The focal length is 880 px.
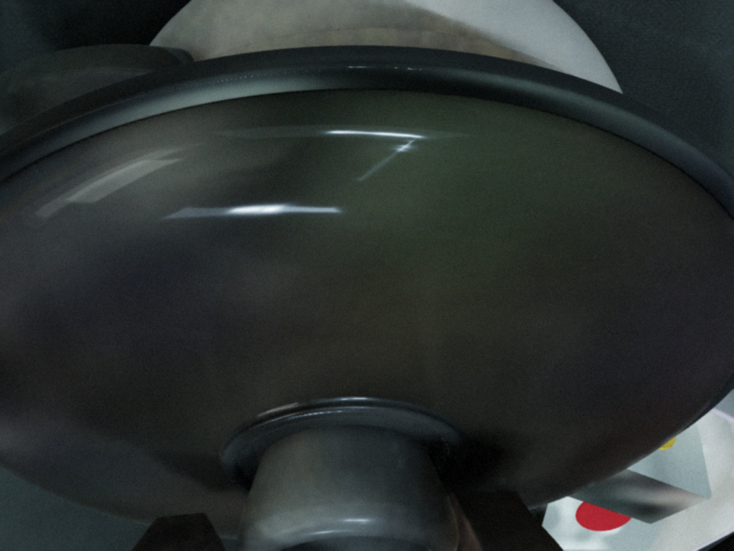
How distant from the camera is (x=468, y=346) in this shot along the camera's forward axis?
0.100m

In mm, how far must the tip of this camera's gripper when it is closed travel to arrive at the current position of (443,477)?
14

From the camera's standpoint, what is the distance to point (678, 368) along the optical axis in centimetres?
11.3

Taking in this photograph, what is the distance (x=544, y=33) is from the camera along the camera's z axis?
14.3 centimetres

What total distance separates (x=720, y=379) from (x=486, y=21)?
0.208 feet

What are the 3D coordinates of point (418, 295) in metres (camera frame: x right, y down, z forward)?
(0.005, 0.002, 0.093)

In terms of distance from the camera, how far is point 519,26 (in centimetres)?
14.0

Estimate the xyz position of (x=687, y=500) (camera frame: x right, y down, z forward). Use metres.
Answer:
(0.085, 0.060, 0.235)

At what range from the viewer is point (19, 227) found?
8.8 centimetres

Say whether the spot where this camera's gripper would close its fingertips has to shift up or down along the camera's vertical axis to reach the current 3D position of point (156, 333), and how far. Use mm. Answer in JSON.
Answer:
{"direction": "up", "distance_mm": 26}

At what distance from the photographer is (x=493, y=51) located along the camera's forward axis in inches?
4.85

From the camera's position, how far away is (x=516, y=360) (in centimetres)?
10.3

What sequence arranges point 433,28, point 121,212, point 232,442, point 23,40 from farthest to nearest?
point 23,40
point 433,28
point 232,442
point 121,212

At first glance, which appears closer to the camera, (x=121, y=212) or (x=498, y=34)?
(x=121, y=212)

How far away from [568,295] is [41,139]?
5.6cm

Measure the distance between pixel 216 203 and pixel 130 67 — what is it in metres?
0.055

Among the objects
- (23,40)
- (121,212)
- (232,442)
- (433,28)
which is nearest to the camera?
(121,212)

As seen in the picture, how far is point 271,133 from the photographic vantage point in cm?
8.0

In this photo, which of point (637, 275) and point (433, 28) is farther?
point (433, 28)

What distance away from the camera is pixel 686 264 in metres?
0.097

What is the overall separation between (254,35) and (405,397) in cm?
6.3

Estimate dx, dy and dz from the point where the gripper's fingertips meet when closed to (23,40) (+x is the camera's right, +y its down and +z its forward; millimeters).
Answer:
(-67, -80, 58)

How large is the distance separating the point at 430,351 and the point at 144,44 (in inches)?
4.32

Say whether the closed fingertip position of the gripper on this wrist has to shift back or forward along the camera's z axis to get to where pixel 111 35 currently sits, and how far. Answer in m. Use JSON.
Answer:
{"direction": "forward", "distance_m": 0.057}

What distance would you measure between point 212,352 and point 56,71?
57 mm

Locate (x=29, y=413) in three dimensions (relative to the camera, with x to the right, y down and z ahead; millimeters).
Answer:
(-42, 17, 111)

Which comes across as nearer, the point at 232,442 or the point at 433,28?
the point at 232,442
